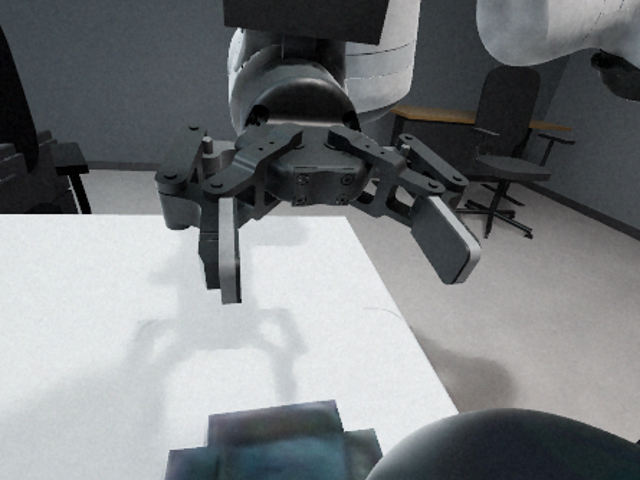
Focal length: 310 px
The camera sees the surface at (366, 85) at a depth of 282 mm.
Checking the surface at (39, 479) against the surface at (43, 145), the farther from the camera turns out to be the surface at (43, 145).
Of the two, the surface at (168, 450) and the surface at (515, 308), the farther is the surface at (515, 308).
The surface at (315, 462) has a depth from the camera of 230 mm.
